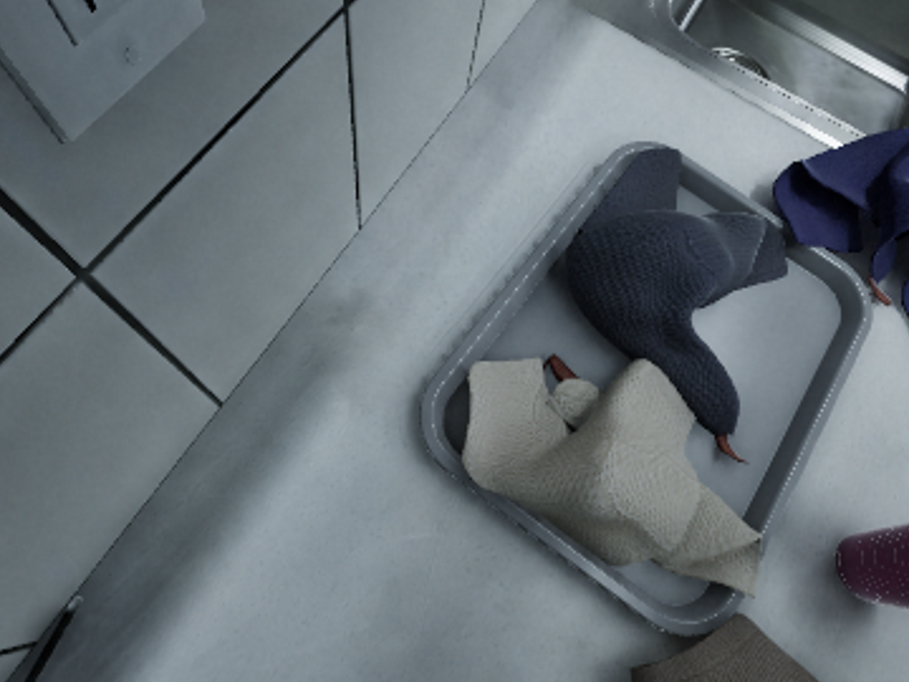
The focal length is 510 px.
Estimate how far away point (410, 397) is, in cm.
43.6
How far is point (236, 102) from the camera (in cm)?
24.4
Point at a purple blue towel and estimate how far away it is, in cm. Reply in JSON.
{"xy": [811, 190], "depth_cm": 55.0}
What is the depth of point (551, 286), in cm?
48.1
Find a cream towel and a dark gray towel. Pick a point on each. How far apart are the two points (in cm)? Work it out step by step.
Cream towel: pixel (513, 418), depth ≈ 42.3 cm
Dark gray towel: pixel (670, 269), depth ≈ 42.6 cm
Gap across the image ≈ 18.1 cm
Depth gap = 42.6 - 42.3 = 0.3 cm
Straight-line distance = sqrt(gap across the image^2 + depth gap^2) = sqrt(18.1^2 + 0.3^2) = 18.1 cm
